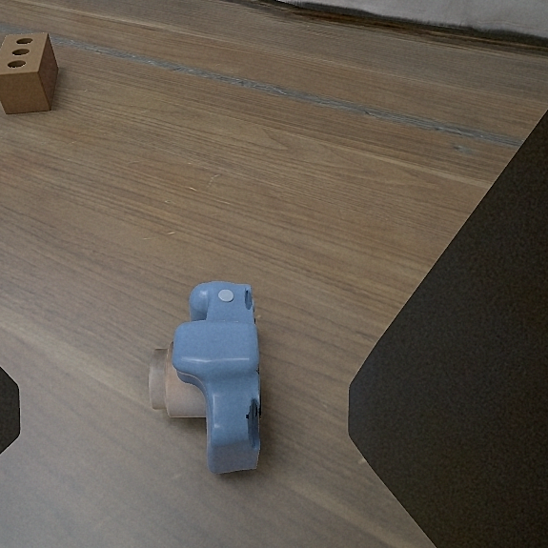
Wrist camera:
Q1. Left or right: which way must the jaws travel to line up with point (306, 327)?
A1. Right

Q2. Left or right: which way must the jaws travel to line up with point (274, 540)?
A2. Right

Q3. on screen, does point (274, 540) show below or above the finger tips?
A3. Below

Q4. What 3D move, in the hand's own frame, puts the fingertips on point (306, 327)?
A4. 61mm to the right, 11mm down, 149mm forward

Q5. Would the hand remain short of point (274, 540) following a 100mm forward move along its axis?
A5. No

